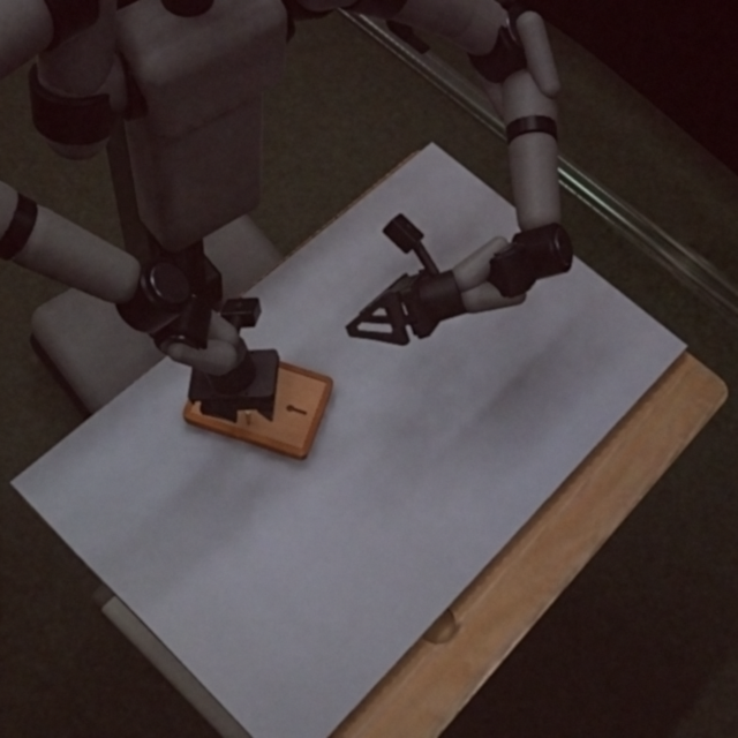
lens-to-point (377,648) distance = 125cm
point (66,531) distance from viewpoint = 128cm
point (486,16) camera depth = 127cm
point (80,393) or point (705,121) farther away = point (705,121)
point (80,393) to point (377,648) dist = 86cm
